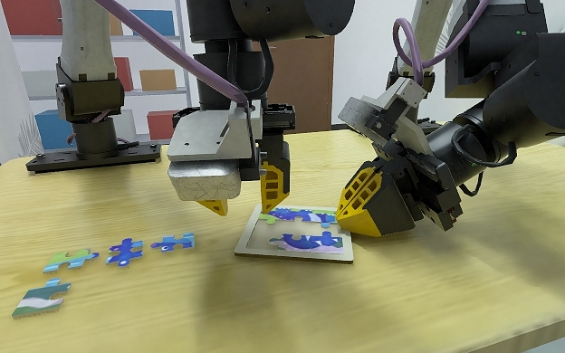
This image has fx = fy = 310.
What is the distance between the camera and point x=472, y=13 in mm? 297 mm.
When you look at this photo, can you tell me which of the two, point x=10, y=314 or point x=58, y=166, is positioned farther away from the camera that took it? Point x=58, y=166.
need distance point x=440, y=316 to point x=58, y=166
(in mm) 560 mm.
